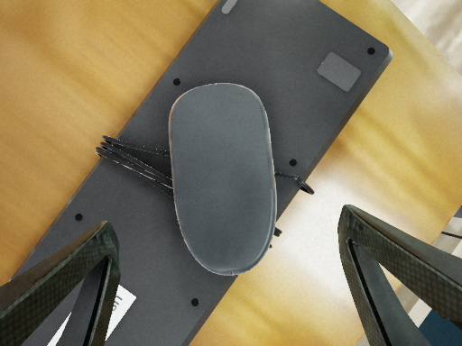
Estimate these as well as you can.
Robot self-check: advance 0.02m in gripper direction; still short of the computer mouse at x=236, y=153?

Yes.

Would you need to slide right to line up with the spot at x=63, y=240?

No.

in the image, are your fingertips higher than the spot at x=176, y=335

Yes.

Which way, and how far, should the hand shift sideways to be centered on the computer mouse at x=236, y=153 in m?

right: 0.008

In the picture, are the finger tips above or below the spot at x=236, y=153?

Below.

